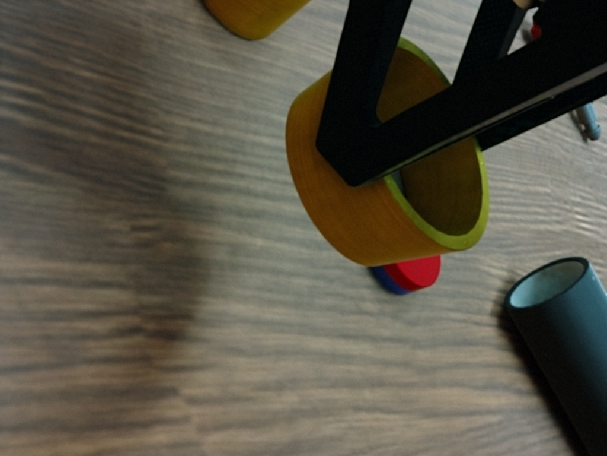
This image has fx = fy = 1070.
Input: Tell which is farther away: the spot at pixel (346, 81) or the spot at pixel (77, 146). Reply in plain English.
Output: I'd go with the spot at pixel (77, 146).
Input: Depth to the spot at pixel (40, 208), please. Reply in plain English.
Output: Maybe 278 millimeters.
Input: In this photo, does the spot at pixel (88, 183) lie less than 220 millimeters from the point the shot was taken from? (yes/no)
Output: No
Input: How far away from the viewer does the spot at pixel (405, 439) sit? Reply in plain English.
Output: Estimated at 375 millimeters.
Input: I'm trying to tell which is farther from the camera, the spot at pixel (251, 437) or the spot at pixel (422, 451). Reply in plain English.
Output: The farther one is the spot at pixel (422, 451).
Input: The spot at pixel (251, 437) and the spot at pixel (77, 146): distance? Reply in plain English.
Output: Best guess: 97 millimeters.
